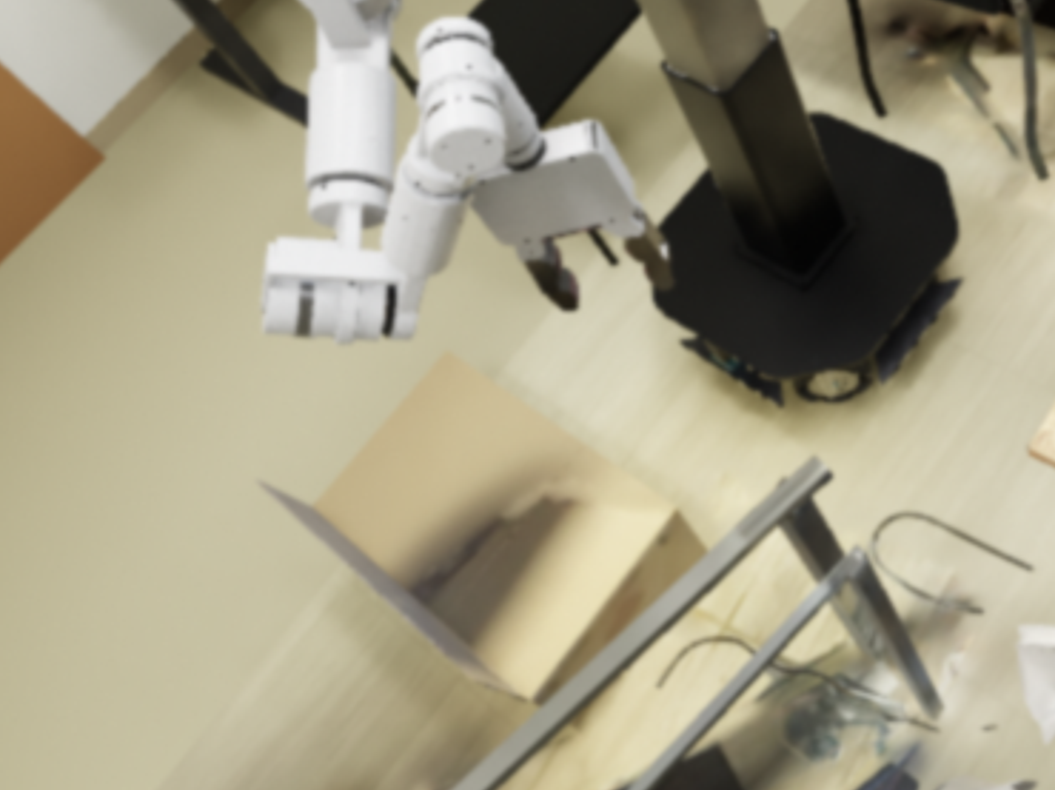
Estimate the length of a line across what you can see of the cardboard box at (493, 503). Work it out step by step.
Actual size ≈ 43.2 cm
Edges: (396, 610), (562, 428)
Apparent size = sqrt((562 - 396)^2 + (610 - 428)^2) = 246 px
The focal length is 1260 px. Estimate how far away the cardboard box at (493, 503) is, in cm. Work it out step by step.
Depth = focal length * actual size / apparent size = 1260 * 43.2 / 246 = 221.3 cm
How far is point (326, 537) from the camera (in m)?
2.144
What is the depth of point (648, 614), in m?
1.553
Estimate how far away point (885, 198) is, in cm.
230.4
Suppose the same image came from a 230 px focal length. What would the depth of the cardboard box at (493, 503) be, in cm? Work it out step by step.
Depth = focal length * actual size / apparent size = 230 * 43.2 / 246 = 40.4 cm
